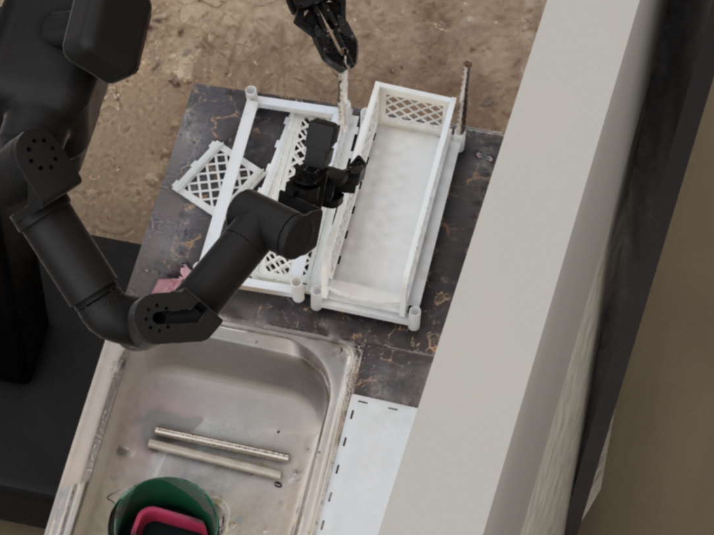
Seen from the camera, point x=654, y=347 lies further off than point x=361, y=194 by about 81 centimetres.
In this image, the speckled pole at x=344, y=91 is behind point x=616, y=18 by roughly 123 centimetres.
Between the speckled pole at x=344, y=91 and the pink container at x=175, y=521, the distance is 78 centimetres.
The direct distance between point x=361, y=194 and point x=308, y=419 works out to 40 centimetres.
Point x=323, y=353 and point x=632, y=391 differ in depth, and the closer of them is point x=323, y=353.
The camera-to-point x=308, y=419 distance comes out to 446 centimetres.
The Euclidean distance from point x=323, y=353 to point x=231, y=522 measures 33 centimetres.
